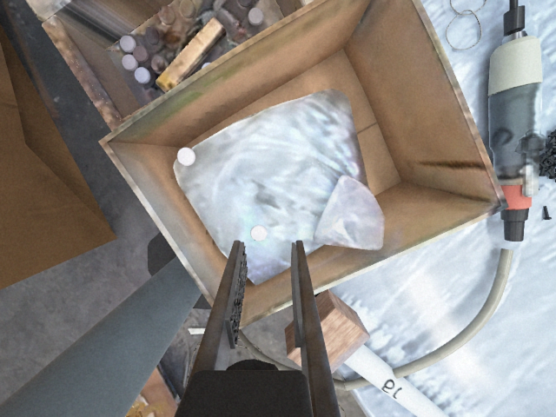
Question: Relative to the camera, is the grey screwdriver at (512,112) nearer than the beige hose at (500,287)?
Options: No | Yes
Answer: Yes

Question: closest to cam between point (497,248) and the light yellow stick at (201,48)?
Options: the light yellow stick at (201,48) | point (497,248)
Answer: the light yellow stick at (201,48)

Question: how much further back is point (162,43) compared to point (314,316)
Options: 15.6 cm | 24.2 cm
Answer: 15.6 cm

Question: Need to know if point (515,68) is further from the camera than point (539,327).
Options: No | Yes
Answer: No

